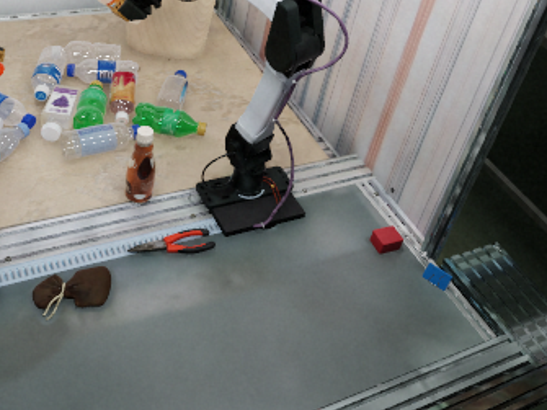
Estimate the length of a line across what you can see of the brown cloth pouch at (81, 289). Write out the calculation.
True size ≈ 12.8 cm
Opposite edges: (34, 301), (110, 282)
Apparent size = √((110 − 34)² + (301 − 282)²) = 78 px
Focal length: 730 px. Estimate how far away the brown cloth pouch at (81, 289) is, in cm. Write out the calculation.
Depth = focal length × true size ÷ apparent size = 730 × 12.8 ÷ 78 = 119.8 cm
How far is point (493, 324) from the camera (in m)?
1.375
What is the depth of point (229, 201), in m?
1.461
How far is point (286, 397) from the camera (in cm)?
116.2
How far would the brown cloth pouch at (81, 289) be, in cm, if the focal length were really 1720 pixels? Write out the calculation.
Depth = focal length × true size ÷ apparent size = 1720 × 12.8 ÷ 78 = 282.3 cm
